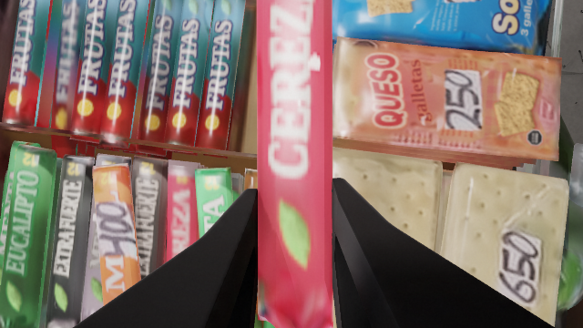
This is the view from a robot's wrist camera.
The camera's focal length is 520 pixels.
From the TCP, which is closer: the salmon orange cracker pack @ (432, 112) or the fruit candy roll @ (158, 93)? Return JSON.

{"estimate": "salmon orange cracker pack"}

